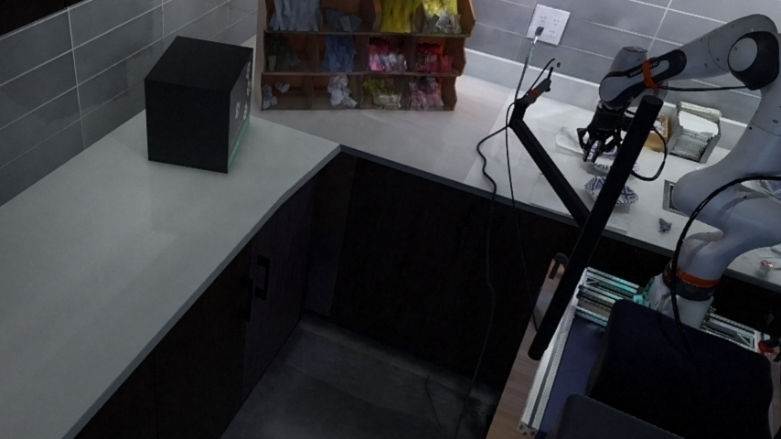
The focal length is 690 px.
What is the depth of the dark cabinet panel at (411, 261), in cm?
230.9
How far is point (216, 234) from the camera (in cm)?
174.0
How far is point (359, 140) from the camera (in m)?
2.182
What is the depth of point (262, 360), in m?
2.323
